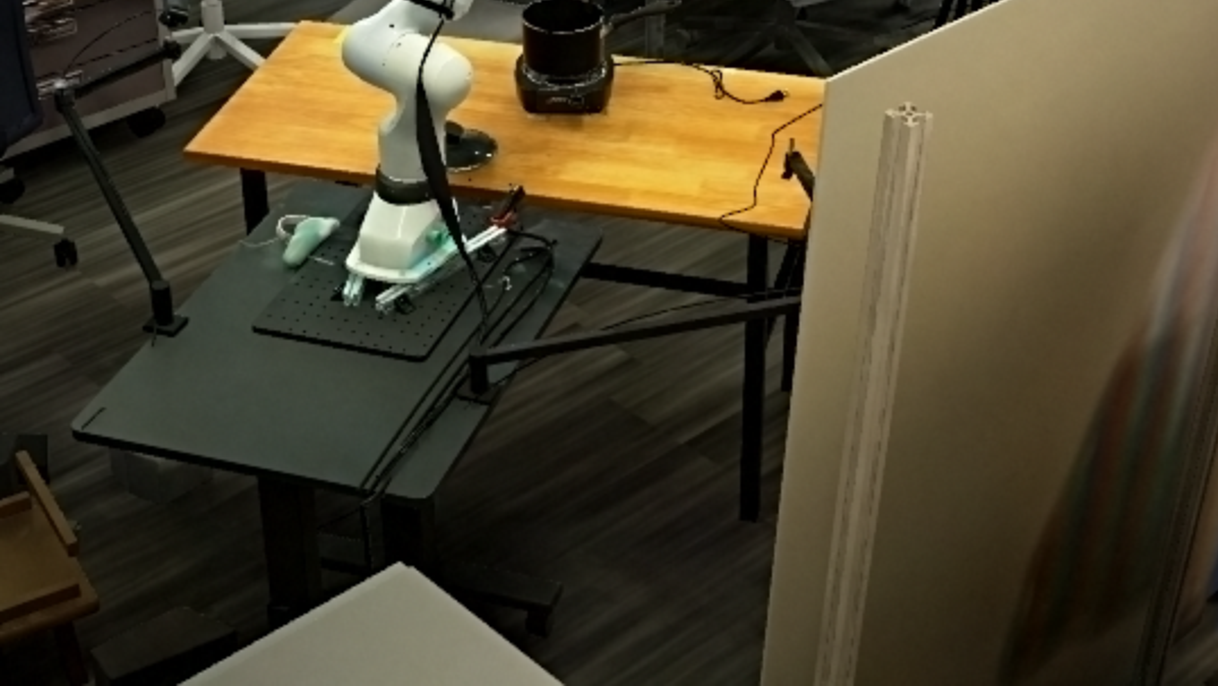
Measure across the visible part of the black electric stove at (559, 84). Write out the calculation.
True size ≈ 19.3 cm
Endpoints: (516, 88), (613, 80)
Size in pixels = √((613 − 516)² + (88 − 80)²) = 97 px
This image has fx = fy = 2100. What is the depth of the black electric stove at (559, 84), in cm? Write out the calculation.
Depth = focal length × true size ÷ size in pixels = 2100 × 19.3 ÷ 97 = 417.8 cm
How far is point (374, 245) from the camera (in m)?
3.53
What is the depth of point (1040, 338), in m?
2.87
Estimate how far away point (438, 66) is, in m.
3.41
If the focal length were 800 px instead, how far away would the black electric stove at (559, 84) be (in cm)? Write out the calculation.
Depth = focal length × true size ÷ size in pixels = 800 × 19.3 ÷ 97 = 159.2 cm
